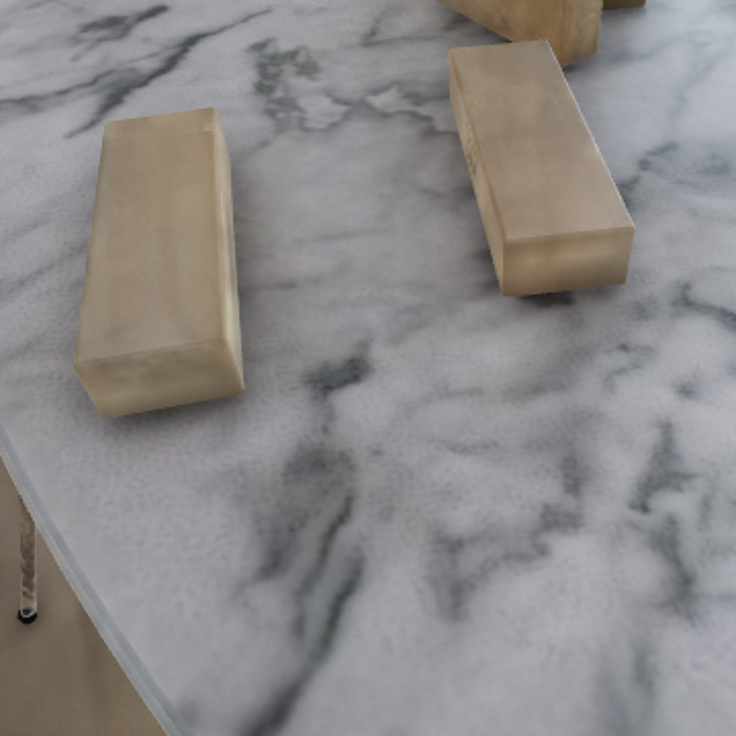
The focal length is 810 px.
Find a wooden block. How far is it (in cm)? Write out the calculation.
Position in the image: (172, 227)
Endpoints: (86, 267), (234, 258)
Size in the image = √((234 − 86)² + (267 − 258)²) = 148 px
True size ≈ 2.6 cm
Depth = focal length × true size / size in the image = 810 × 2.6 / 148 = 14.2 cm
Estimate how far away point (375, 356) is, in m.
0.149
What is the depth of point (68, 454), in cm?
13.6
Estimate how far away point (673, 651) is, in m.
0.111
